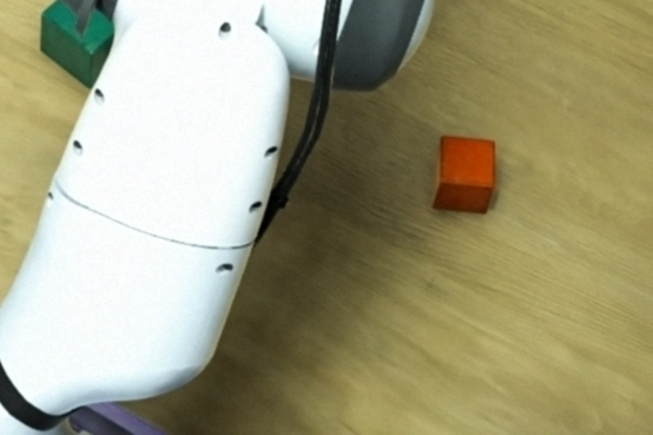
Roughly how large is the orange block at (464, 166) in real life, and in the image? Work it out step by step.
Physical size ≈ 5.4 cm
Edges: (460, 211), (467, 137)
Apparent size = √((467 - 460)² + (211 - 137)²) = 74 px
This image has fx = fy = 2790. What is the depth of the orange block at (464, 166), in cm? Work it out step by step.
Distance = focal length · physical size / apparent size = 2790 · 5.4 / 74 = 203.6 cm
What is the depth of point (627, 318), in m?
1.95
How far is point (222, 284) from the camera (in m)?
1.44
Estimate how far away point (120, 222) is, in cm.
141.9
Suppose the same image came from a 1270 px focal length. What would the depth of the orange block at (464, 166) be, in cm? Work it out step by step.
Distance = focal length · physical size / apparent size = 1270 · 5.4 / 74 = 92.7 cm
